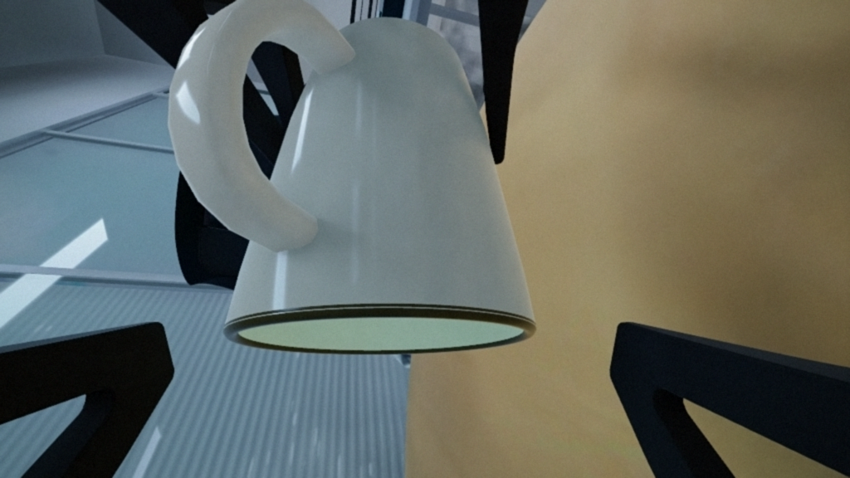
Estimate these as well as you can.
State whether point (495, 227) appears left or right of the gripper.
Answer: Right.
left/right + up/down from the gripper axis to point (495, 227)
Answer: 2.4 centimeters to the right and 2.6 centimeters up.
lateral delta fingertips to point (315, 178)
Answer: 1.6 centimeters to the left.
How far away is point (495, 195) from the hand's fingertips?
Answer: 4.4 centimeters.
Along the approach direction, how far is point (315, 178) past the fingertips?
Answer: 0.7 centimeters.
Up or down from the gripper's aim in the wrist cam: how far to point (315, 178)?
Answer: 3.7 centimeters up.
